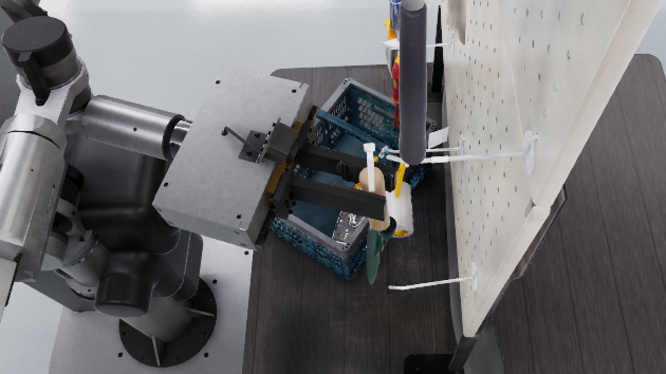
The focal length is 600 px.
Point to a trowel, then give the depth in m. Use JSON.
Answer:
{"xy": [375, 236], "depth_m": 0.587}

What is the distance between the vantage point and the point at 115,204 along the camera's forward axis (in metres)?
0.991

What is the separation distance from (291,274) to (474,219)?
515mm

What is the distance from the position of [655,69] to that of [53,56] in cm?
120.5

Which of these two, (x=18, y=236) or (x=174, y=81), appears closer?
(x=18, y=236)

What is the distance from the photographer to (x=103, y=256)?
1.078 m

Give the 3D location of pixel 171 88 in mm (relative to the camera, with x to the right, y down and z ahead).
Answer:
(-609, -374, 2250)

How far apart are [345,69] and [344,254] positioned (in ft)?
1.693

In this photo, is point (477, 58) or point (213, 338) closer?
point (477, 58)

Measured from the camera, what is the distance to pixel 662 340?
1.008 m

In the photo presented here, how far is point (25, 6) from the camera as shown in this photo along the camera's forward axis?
797 millimetres

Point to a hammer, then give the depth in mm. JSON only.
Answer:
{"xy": [415, 58], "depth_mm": 336}

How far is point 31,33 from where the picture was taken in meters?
0.483

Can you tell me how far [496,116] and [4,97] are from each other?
603 mm

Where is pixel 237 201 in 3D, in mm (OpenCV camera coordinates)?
(-75, 11, 464)

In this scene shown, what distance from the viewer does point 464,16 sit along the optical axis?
0.222 metres

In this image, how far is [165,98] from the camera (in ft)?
7.316

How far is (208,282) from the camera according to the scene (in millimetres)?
1547

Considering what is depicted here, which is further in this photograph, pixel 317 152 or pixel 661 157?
pixel 661 157
